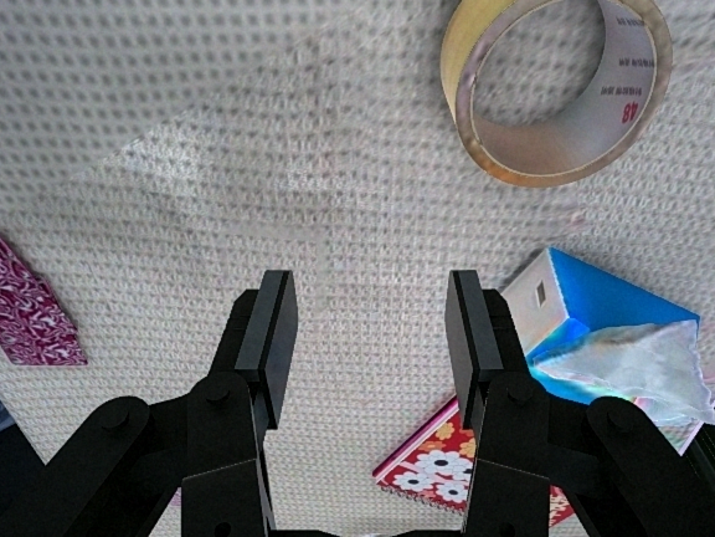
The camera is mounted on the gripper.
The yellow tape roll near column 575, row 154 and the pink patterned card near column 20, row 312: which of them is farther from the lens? The pink patterned card, I'd say.
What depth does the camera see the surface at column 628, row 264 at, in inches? 12.4 in from the camera.
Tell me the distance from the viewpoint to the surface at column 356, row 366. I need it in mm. The surface at column 356, row 366 sits about 383 mm away.
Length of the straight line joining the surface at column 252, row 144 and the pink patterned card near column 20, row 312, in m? That's roughly 0.211 m.
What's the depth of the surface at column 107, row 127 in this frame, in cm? Roughly 27.0 cm.
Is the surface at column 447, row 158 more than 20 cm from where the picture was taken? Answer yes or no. yes
